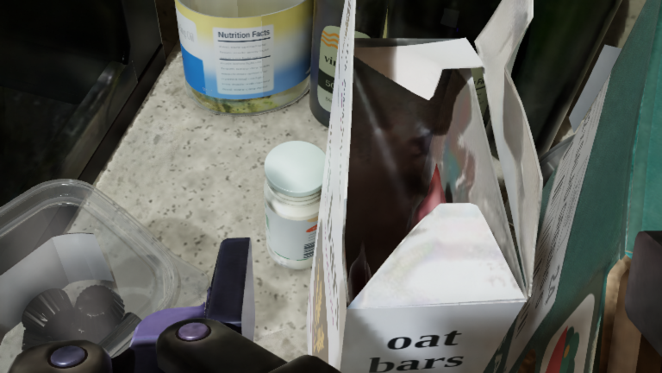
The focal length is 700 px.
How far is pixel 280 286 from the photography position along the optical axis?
0.512m

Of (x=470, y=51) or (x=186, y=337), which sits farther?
(x=470, y=51)

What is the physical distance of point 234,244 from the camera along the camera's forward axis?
149 millimetres

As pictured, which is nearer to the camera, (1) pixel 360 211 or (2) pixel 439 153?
(2) pixel 439 153

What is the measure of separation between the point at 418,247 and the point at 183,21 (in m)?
0.371

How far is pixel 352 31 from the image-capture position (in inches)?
8.16

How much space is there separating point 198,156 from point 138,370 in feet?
1.562

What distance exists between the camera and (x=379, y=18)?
0.500 meters

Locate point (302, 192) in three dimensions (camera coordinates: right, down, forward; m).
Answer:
(-0.018, 0.004, 0.441)

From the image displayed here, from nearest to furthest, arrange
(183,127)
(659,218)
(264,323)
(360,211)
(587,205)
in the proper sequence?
(659,218) → (587,205) → (360,211) → (264,323) → (183,127)

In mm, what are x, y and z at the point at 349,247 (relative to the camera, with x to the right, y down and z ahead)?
(11, 36, 415)

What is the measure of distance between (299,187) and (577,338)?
249 mm

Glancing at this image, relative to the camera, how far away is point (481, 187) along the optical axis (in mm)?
261

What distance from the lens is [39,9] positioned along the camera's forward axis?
0.554 metres

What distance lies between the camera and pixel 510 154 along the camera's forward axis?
229 mm

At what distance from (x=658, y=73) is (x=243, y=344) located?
7.90 inches

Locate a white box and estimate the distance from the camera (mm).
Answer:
(441, 325), 229 mm

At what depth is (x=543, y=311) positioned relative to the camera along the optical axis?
28.2cm
